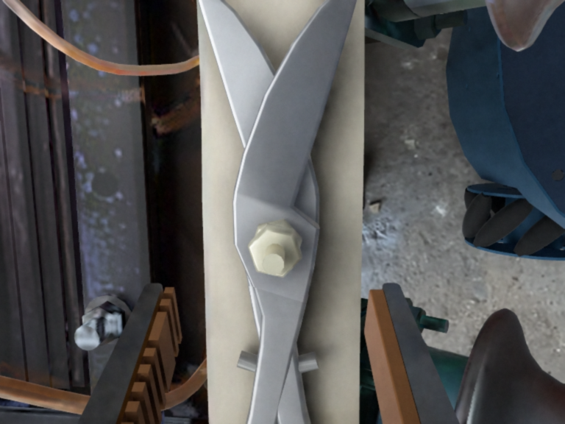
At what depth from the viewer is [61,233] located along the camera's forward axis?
25.4 cm

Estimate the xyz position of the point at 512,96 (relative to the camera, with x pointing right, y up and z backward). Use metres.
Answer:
(0.241, 0.122, -0.490)

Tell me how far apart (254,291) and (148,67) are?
0.449 ft

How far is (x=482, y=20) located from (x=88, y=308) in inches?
20.55

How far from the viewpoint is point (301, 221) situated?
0.124 m

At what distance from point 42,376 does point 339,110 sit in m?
0.234

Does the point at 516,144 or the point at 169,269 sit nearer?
the point at 169,269

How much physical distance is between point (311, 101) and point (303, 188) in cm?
2.4

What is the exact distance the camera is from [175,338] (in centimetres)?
10.7

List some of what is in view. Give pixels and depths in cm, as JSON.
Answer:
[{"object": "teal handled metal snips", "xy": [263, 227], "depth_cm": 11.9}]

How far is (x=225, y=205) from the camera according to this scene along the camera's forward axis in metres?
0.138

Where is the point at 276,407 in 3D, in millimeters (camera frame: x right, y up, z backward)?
(-2, -59, -140)

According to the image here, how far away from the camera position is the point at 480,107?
21.99 inches

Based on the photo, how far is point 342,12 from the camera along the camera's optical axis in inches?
4.58

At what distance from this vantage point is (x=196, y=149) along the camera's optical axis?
0.932 feet

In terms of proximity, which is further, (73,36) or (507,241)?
(507,241)

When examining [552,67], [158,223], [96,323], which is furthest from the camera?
[552,67]

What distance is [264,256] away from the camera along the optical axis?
10.9 cm
